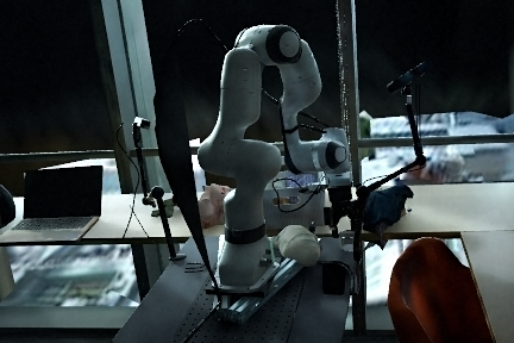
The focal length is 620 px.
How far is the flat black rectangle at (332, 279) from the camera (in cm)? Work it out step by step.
Real span ≈ 6.6 cm
Edges: (322, 279), (345, 279)
Span in the image = 345 - 322 = 23 px
Depth = focal length × real span / span in the image = 620 × 6.6 / 23 = 177.9 cm
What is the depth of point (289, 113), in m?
1.86
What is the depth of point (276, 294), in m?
1.77
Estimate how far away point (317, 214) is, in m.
2.23
